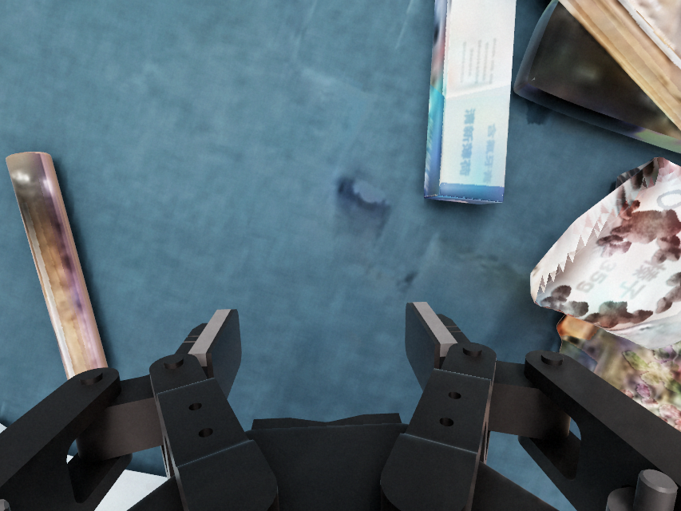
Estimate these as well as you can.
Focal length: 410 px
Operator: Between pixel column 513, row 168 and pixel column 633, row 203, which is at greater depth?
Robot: pixel column 513, row 168
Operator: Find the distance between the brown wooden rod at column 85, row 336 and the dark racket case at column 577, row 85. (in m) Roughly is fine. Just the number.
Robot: 0.34
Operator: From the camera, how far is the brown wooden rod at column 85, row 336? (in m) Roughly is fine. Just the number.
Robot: 0.26
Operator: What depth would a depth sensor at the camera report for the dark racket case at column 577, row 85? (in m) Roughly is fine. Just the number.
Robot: 0.24
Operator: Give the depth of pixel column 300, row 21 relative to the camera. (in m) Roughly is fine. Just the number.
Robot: 0.26
